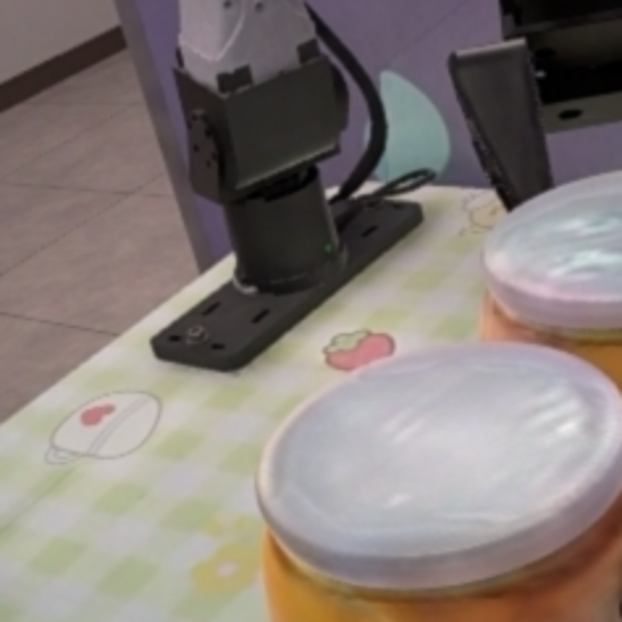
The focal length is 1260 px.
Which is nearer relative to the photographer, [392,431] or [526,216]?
[392,431]

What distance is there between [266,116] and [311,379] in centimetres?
14.2

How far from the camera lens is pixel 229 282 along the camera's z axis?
777 mm

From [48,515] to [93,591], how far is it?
75 millimetres

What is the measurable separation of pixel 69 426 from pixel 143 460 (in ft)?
0.23

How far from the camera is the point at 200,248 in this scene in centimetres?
118.3

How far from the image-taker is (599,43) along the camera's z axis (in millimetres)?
330

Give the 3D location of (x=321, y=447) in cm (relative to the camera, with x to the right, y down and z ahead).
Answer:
(0.2, 2.1, 19.2)

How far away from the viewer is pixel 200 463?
623 mm

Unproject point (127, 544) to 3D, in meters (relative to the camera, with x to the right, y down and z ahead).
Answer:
(-0.085, 0.108, 0.576)

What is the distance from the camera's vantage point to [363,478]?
0.18 m

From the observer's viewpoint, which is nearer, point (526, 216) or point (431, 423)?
point (431, 423)

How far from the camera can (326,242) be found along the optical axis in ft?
2.45

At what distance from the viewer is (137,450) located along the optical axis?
25.54 inches

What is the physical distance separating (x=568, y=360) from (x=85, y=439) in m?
0.51

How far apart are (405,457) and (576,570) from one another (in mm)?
30

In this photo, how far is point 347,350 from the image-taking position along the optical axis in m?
0.69

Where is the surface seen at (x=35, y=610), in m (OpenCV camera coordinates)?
(-0.121, 0.132, 0.548)

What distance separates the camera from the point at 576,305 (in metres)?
0.21

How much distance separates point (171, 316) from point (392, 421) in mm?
598
